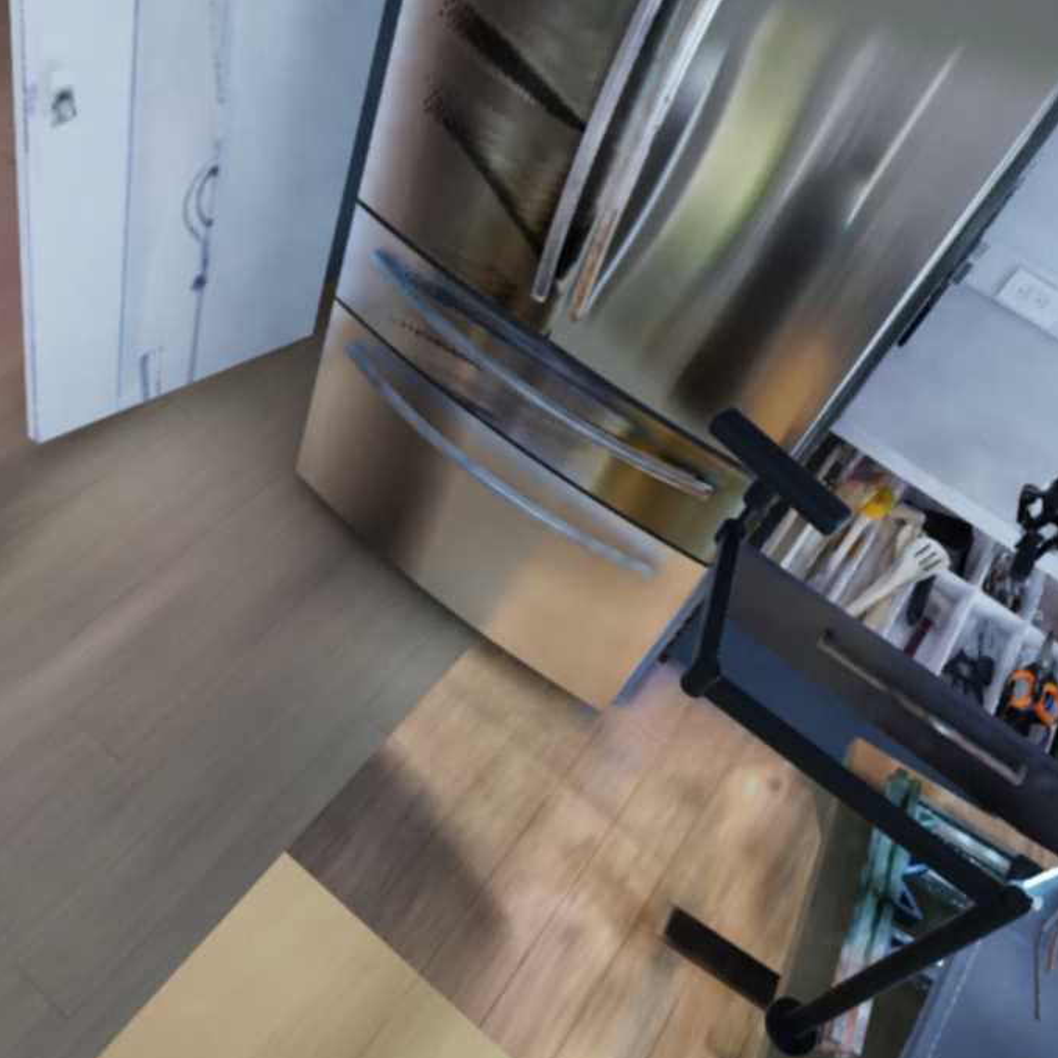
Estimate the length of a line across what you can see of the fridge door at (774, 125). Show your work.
True size: about 43.5 cm
Edges: (664, 72), (965, 218)
Apparent size = sqrt((965 - 664)^2 + (218 - 72)^2) = 335 px
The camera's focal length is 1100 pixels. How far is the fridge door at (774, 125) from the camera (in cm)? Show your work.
Depth = focal length * true size / apparent size = 1100 * 43.5 / 335 = 142.8 cm
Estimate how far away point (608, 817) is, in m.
2.296
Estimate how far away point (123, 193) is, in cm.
220.4
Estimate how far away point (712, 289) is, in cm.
167.1
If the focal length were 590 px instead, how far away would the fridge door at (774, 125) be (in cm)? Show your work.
Depth = focal length * true size / apparent size = 590 * 43.5 / 335 = 76.6 cm
